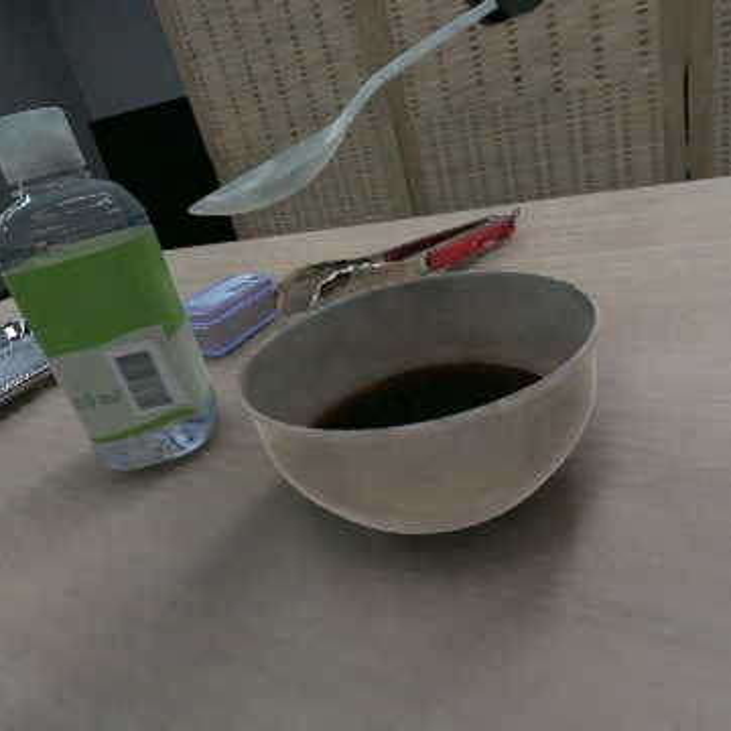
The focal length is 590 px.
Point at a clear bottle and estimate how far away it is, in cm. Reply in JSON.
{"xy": [59, 283], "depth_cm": 23.2}
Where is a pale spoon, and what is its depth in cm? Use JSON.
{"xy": [291, 179], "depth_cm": 15.8}
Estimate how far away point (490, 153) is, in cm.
108.9
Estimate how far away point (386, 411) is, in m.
0.226
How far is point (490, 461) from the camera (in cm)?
15.0
